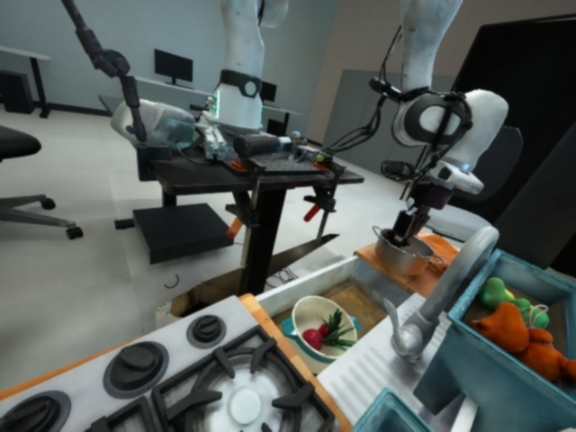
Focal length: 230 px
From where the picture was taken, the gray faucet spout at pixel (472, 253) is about 28.2 centimetres away.
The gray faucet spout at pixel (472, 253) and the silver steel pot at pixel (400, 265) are 26.3 centimetres apart.
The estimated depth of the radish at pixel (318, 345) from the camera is 39.7 centimetres.
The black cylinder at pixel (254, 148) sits 57.1 centimetres from the camera.
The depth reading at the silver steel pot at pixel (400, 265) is 53.2 centimetres.
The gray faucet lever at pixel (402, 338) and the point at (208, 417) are 25.0 centimetres apart.
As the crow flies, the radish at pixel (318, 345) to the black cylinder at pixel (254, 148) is 45.2 centimetres.
